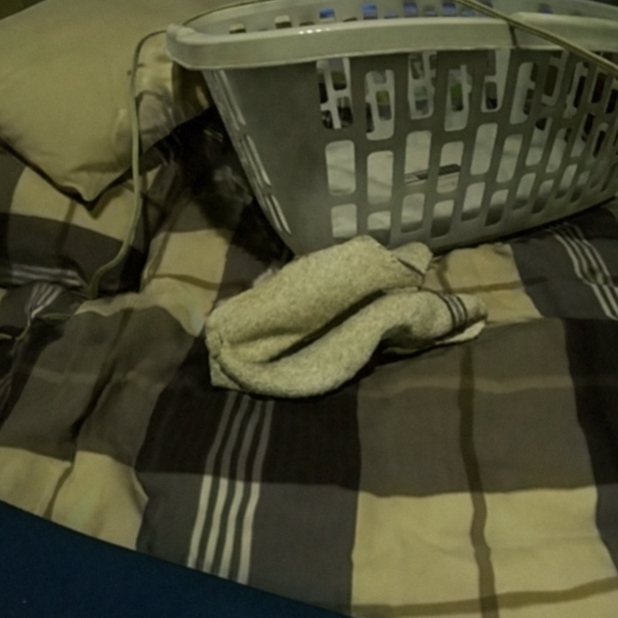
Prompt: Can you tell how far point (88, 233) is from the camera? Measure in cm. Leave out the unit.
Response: 46.4

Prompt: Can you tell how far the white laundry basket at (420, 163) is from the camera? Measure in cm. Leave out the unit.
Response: 64.3

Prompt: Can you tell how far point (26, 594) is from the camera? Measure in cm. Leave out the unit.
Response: 20.0

